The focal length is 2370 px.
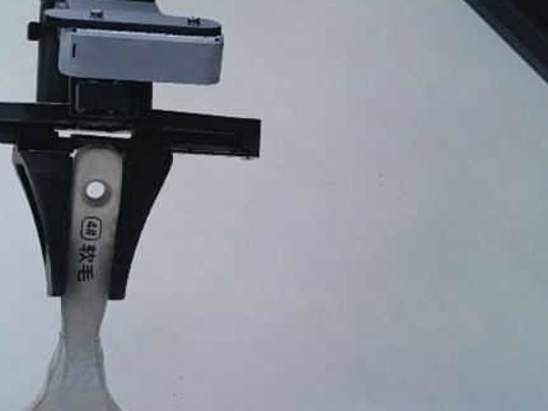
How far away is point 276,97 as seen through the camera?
60.82 inches

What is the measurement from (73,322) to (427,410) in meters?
0.307

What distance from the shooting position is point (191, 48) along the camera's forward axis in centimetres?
108.5

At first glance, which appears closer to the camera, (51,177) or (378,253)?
(51,177)

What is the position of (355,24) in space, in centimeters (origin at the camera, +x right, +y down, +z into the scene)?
(5.5, -12.2, 160.5)

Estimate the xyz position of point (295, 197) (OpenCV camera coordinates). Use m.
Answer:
(0.014, -0.005, 1.488)

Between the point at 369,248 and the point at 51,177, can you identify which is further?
the point at 369,248

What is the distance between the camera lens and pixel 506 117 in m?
1.571

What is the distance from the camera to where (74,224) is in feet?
3.754

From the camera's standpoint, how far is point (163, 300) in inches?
55.64

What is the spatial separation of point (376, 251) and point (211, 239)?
10.4cm

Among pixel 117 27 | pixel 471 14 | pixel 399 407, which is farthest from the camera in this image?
pixel 471 14

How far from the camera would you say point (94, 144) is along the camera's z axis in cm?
113.8

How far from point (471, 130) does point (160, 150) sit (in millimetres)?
442

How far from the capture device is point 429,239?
1485 millimetres

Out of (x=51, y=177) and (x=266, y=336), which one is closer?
(x=51, y=177)

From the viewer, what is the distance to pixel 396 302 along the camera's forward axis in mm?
1445

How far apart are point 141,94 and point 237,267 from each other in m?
0.308

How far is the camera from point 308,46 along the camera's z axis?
158.2 centimetres

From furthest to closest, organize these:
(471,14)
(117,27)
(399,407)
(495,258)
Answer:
(471,14) > (495,258) > (399,407) > (117,27)

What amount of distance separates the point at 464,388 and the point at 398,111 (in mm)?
227

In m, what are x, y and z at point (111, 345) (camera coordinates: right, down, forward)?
(-0.095, 0.082, 1.384)

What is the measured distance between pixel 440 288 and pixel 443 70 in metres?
0.192
